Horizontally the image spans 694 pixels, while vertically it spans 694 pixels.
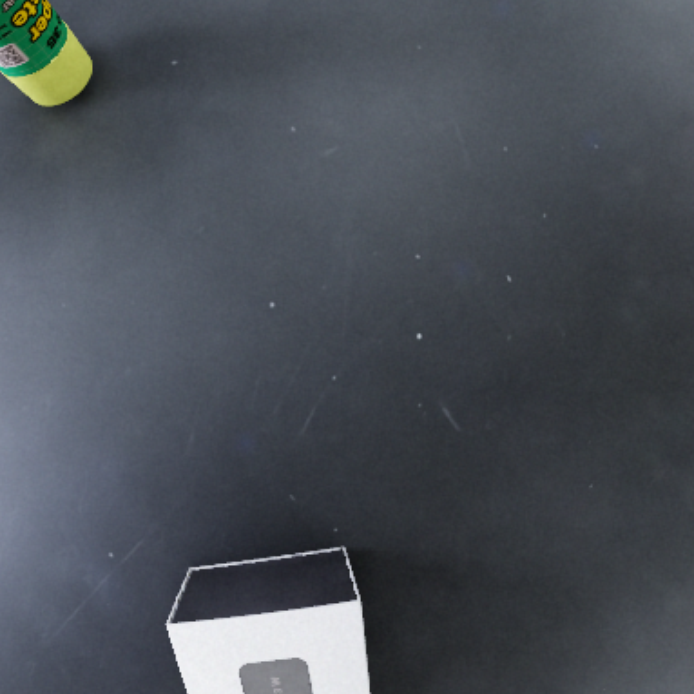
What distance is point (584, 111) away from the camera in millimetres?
201

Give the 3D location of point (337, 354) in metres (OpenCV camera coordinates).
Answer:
(-0.003, 0.003, 0.185)

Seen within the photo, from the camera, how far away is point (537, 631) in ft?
0.645

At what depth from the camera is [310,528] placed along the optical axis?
183 mm

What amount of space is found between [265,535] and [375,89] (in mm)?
186

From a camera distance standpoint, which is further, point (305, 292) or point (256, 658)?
point (305, 292)

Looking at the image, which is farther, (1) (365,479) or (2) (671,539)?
(2) (671,539)

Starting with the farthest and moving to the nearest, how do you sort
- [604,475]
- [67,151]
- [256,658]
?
[604,475], [67,151], [256,658]

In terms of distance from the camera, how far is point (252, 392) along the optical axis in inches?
7.14

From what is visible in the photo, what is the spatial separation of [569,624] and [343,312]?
0.181 m

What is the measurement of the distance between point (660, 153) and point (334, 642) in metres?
0.264

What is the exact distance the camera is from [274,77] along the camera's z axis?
7.24 inches

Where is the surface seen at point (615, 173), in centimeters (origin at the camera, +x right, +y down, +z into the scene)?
(12.4, -8.7, 20.2)

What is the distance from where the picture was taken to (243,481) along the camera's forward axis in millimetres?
180

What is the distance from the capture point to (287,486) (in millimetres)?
182

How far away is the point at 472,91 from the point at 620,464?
17.4 cm

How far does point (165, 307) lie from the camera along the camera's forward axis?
17.8cm
